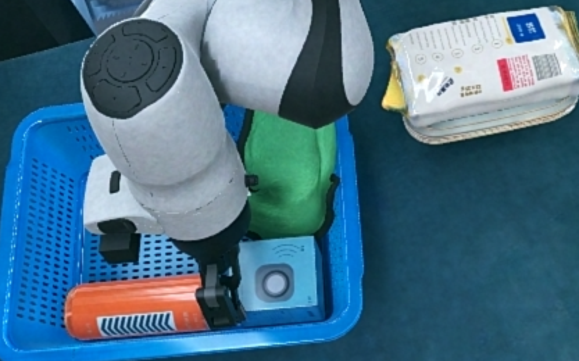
is the orange drink can at x=124, y=311 further away than 1.2 m from cam
Write 1 for yes and 0 for no.
=> 0
What depth would a depth sensor at the camera report for the white package at x=536, y=65 (metres)? Reply in plain English.
=> That's 0.804 m.
What's the distance to the surface at x=71, y=153 from the camera position (metres)? Reply in plain English.
=> The surface at x=71, y=153 sits about 0.925 m away.
